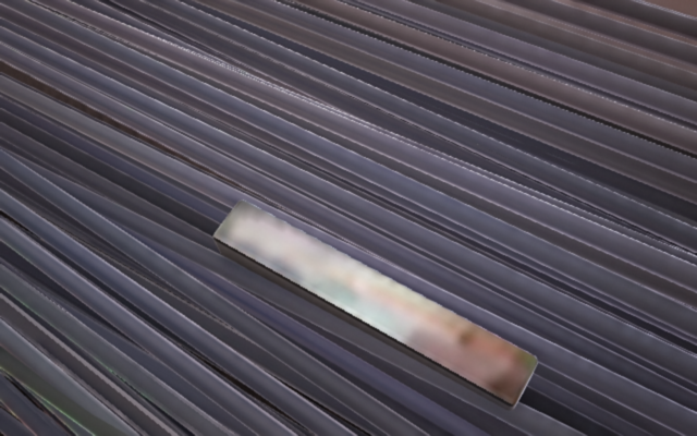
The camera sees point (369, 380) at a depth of 40.2 centimetres.
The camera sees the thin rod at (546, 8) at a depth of 46.9 centimetres.
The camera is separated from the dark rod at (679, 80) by 43.8 centimetres.
